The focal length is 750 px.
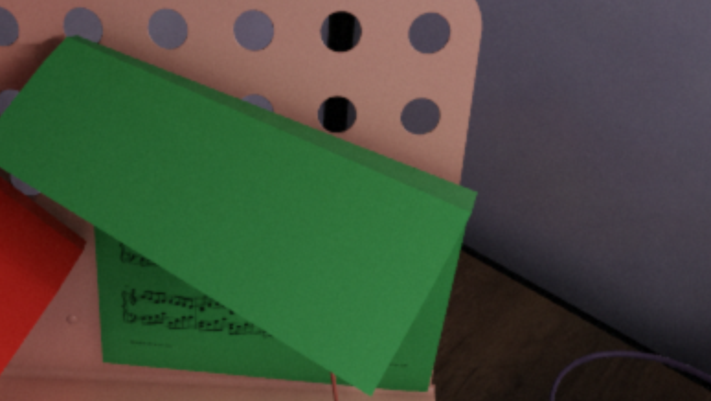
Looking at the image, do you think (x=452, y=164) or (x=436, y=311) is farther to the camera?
(x=436, y=311)

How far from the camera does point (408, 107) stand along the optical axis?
48.08 inches

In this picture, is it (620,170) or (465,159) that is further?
(465,159)

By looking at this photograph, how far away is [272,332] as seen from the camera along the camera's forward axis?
0.325 meters

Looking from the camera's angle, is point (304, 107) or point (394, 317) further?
point (304, 107)

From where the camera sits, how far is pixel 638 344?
1.156 meters

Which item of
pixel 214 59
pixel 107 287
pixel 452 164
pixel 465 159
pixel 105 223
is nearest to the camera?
pixel 105 223

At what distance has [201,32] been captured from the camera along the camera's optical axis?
373mm

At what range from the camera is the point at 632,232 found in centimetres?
108.4

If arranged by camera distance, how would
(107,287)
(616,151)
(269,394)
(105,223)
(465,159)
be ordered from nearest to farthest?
(105,223) → (107,287) → (269,394) → (616,151) → (465,159)

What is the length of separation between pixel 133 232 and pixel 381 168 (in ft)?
0.405

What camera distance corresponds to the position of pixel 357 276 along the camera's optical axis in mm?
340

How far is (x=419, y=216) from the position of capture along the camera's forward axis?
35.9cm

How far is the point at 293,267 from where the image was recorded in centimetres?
33.6

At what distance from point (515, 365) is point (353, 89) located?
2.480ft

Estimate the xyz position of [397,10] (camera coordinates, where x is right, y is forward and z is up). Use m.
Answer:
(0.019, 0.373, 0.091)

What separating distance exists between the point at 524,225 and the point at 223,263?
922 millimetres

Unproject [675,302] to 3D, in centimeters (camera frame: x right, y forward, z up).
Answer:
(44.1, 109.9, -14.3)

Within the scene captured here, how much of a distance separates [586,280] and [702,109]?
333 millimetres

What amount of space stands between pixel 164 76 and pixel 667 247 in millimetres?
873

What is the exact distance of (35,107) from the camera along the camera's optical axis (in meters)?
0.339

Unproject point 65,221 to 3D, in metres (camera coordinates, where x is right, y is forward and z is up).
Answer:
(-0.168, 0.420, -0.012)

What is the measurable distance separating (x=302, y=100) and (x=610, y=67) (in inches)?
27.12
